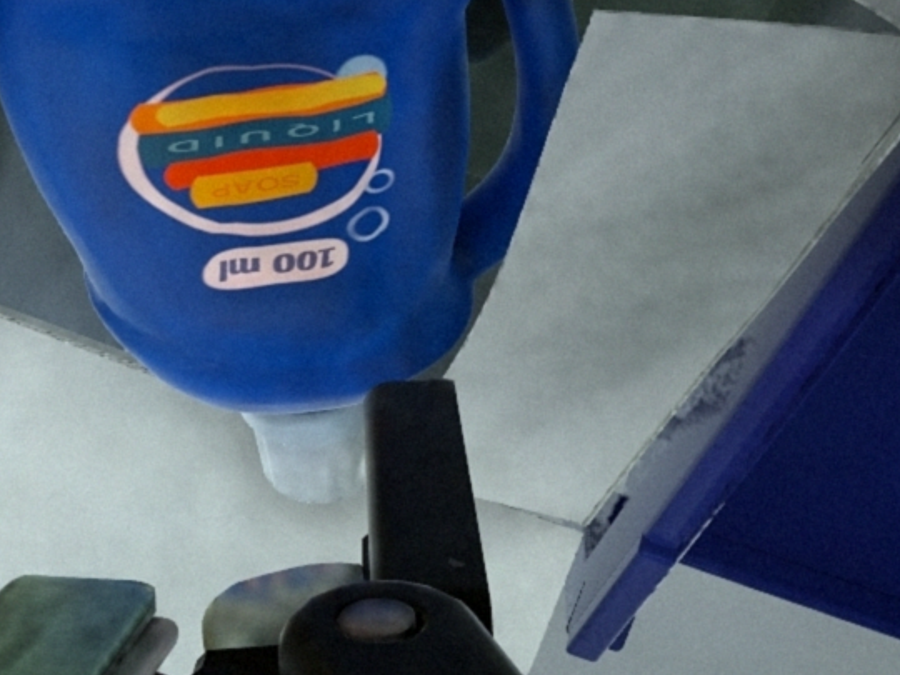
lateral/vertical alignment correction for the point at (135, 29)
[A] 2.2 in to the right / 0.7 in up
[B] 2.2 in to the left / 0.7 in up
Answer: [B]
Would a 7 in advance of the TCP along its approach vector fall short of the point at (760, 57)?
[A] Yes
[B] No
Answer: [B]
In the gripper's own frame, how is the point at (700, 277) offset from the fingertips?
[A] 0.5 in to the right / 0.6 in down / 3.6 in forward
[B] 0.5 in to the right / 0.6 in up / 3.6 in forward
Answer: [A]
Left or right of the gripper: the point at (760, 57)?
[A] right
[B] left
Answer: [A]
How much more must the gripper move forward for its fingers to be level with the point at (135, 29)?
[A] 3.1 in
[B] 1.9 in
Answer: [A]
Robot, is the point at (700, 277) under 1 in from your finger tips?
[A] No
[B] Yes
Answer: [A]
